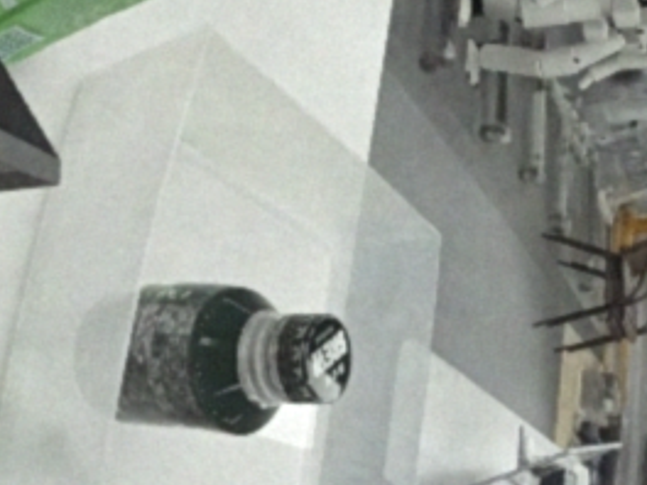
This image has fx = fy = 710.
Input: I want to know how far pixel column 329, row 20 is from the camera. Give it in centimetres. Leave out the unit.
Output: 57.5
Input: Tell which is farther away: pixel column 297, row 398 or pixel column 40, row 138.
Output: pixel column 297, row 398
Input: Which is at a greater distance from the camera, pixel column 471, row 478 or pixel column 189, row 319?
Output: pixel column 471, row 478
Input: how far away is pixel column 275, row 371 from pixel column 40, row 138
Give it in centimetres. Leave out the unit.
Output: 15.2
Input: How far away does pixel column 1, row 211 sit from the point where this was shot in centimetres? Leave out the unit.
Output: 30.9
